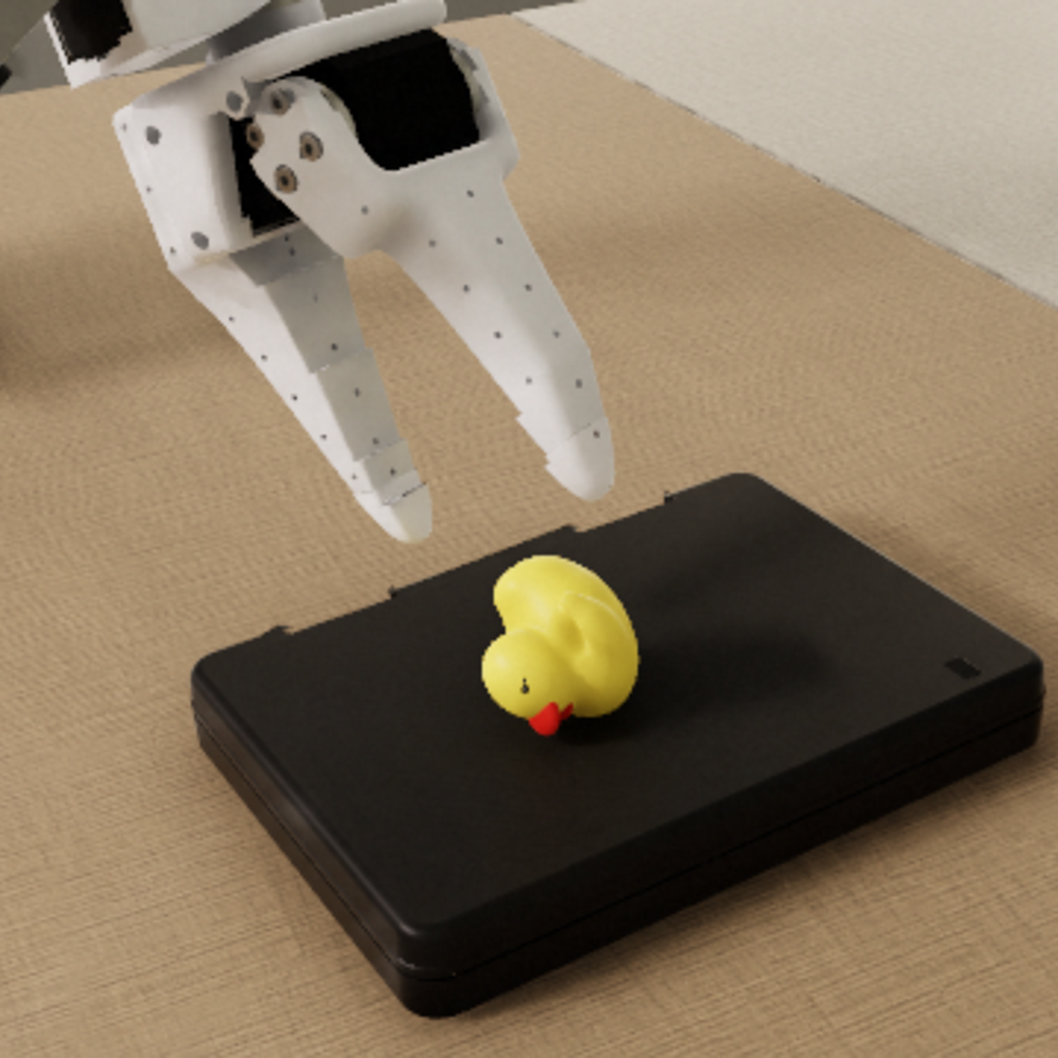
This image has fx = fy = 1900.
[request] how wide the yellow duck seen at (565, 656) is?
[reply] 3.0 cm
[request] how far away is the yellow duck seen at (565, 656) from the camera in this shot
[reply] 36.9 cm
